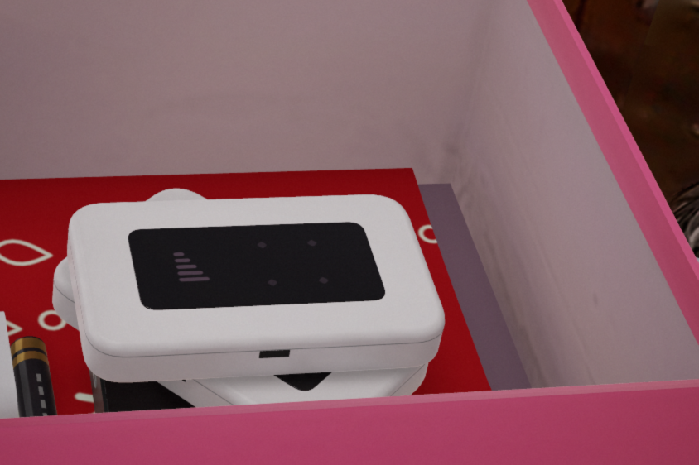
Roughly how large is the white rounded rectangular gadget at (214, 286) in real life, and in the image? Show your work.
True size ≈ 9.6 cm
Edge pixels: (73, 294), (430, 276)
Size in the image = sqrt((430 - 73)^2 + (294 - 276)^2) = 357 px
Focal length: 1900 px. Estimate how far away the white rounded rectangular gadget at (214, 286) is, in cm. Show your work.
Depth = focal length * true size / size in the image = 1900 * 9.6 / 357 = 51.1 cm
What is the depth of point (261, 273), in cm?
50.5
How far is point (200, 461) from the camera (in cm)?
41.0
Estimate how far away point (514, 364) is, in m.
0.572
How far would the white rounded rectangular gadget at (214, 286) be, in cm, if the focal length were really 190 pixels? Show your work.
Depth = focal length * true size / size in the image = 190 * 9.6 / 357 = 5.1 cm
